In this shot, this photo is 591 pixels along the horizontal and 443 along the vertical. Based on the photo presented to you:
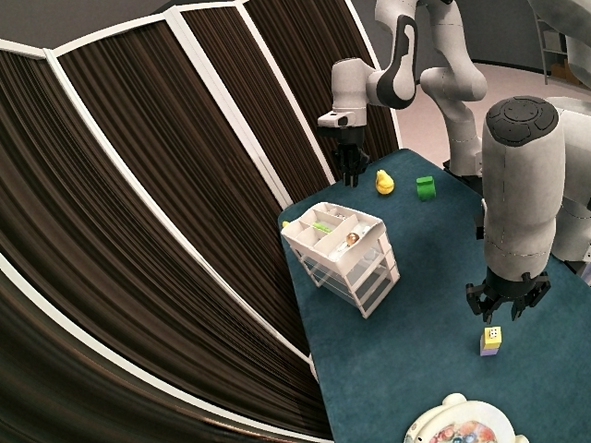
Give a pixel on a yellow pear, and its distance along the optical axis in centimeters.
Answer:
(382, 177), 94.1 centimeters

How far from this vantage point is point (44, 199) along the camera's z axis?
10.38 inches

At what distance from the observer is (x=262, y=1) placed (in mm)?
1056

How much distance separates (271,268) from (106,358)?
933 mm

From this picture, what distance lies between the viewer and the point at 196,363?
41.5 cm

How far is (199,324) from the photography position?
0.529m

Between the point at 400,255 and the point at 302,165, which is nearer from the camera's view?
the point at 400,255

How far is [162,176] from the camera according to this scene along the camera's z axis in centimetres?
72.1

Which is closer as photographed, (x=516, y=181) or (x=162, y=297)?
(x=516, y=181)

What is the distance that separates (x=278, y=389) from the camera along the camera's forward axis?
65.4 centimetres

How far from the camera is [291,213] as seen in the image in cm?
119.2

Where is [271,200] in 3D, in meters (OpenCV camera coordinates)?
(-0.110, -0.094, 1.190)

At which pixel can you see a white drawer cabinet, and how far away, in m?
(351, 278), 0.568 m

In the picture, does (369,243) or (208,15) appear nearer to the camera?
(369,243)

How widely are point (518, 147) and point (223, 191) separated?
3.015 feet

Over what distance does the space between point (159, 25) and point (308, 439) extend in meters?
1.376

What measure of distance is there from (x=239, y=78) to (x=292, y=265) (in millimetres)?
806

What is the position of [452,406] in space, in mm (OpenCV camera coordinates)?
(302, 357, 360)

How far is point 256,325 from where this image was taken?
94.8cm

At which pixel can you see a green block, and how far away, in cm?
(424,185), 85.7 cm

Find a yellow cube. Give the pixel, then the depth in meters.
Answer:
(497,342), 0.371 meters
